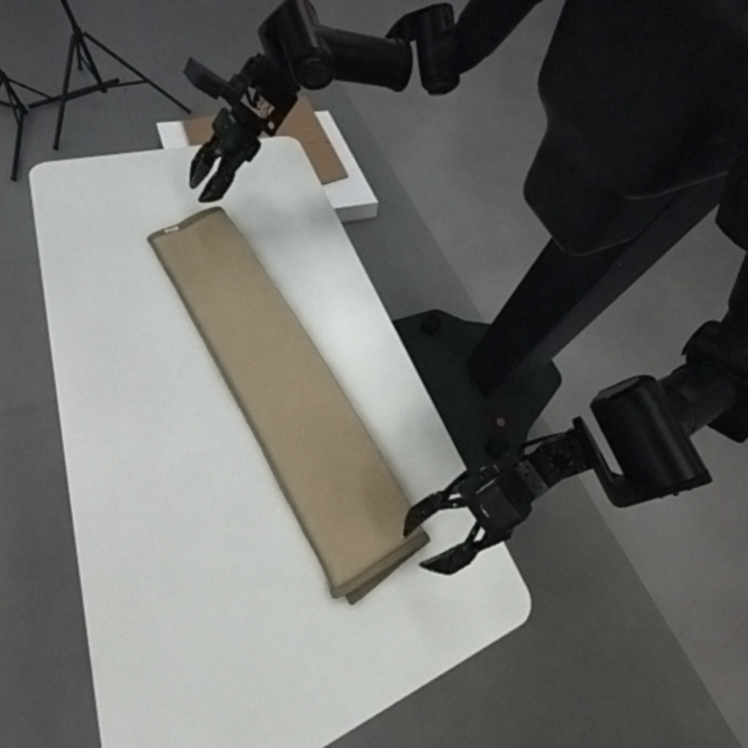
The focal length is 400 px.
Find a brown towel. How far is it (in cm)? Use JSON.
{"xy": [369, 517], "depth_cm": 64.9}
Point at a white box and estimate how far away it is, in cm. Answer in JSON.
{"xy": [347, 198], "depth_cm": 194.7}
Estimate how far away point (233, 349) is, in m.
0.748
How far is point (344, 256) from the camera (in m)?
0.906
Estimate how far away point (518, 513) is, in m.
0.406
